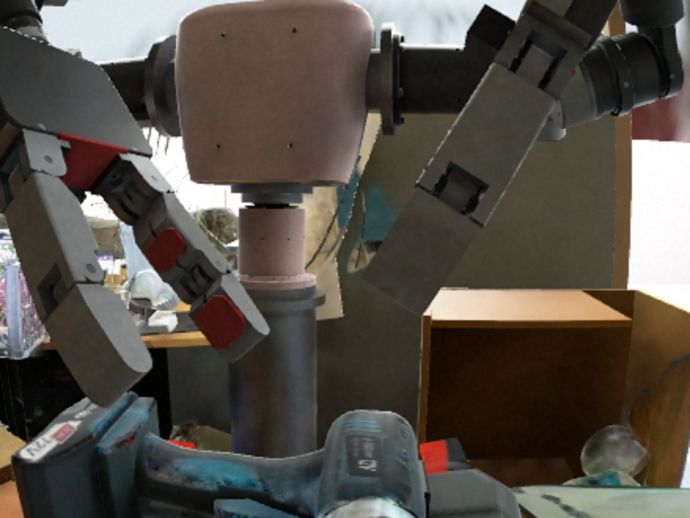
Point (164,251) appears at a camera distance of 35.1 centimetres.
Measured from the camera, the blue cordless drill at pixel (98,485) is 26.3 centimetres away.
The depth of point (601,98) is 44.5 centimetres.
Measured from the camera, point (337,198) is 151.0 centimetres away.
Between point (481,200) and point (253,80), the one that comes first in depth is point (481,200).
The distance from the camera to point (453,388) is 142.3 centimetres.
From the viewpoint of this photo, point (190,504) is 26.6 centimetres away.
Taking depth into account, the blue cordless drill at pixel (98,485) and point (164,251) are 15.9 centimetres apart.
